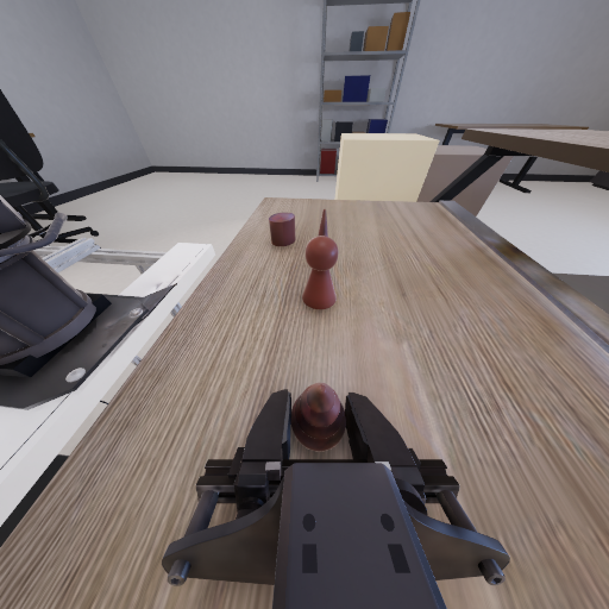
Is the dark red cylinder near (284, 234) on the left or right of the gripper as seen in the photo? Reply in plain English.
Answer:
In this image, the dark red cylinder near (284, 234) sits on the gripper's left.
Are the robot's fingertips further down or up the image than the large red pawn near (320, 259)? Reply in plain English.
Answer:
In the image, the robot's fingertips appear further down.
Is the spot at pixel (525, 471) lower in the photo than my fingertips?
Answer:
Yes.
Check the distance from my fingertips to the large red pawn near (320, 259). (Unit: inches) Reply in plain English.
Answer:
Straight-line range from the fingertips to the large red pawn near (320, 259): 4.4 in.
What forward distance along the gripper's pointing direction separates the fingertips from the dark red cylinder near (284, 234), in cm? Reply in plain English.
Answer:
Ignoring sideways offset, the dark red cylinder near (284, 234) is ahead of the fingertips along the gripper's pointing direction by 20.5 cm.
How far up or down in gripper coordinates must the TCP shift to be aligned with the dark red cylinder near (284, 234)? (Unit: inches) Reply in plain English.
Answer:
The gripper's vertical error to the dark red cylinder near (284, 234), expressed in its own frame, is 4.9 in up.
